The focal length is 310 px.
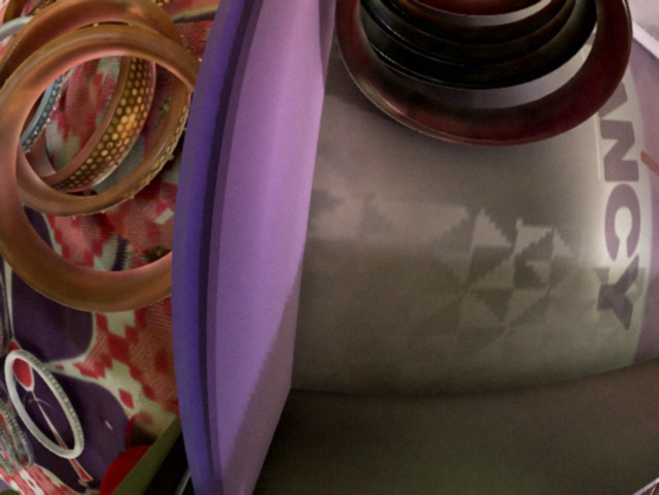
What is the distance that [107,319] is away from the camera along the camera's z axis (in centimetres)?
9.3

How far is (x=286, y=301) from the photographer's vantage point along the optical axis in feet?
0.207

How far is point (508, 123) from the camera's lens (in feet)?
0.232

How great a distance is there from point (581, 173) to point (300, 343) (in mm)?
115

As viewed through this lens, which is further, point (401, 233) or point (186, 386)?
point (401, 233)

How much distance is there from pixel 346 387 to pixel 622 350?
13.0 cm

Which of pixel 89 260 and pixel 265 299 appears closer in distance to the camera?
pixel 265 299

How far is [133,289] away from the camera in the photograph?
0.070 metres

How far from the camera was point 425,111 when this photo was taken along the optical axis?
76 millimetres

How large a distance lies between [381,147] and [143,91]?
0.077 metres

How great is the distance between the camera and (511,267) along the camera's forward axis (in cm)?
8.5

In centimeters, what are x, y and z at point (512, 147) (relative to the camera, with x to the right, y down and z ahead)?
(5.9, -3.2, 8.2)

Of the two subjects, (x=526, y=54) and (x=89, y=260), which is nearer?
(x=526, y=54)

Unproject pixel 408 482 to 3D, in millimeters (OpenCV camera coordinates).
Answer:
(16, 47, 47)

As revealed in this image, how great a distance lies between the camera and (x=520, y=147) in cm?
8.2

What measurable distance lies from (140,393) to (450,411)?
0.111m

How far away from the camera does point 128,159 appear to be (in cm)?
8.7
